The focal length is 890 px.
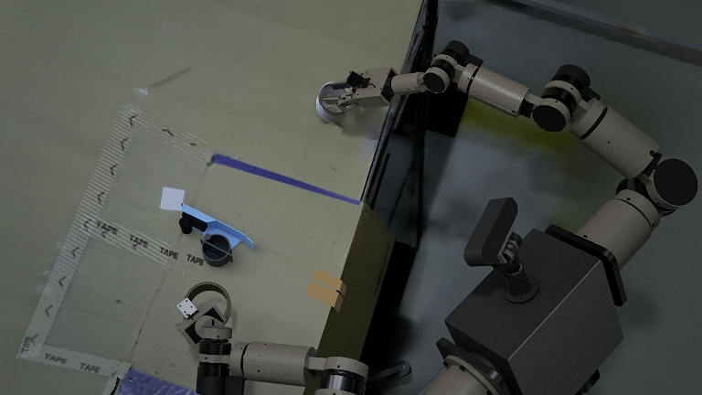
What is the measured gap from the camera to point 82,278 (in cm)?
203.7

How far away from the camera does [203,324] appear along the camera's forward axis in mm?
1621

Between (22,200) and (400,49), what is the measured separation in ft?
3.343

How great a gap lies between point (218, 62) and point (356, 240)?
1.946ft

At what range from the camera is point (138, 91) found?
7.336 feet

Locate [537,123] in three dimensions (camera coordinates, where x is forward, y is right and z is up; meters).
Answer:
(1.878, 0.396, 0.156)

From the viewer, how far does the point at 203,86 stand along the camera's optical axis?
7.391ft

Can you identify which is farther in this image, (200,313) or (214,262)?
(214,262)

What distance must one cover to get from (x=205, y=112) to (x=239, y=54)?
0.191m

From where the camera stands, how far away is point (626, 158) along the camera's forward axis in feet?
6.063

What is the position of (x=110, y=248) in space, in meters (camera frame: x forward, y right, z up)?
(2.069, -0.563, -0.118)

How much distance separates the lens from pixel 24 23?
7.534 ft

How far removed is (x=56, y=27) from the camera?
7.534ft

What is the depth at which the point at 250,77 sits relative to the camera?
89.42 inches

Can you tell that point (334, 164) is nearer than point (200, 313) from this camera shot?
No

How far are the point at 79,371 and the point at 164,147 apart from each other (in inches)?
22.52

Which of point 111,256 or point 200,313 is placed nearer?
point 200,313
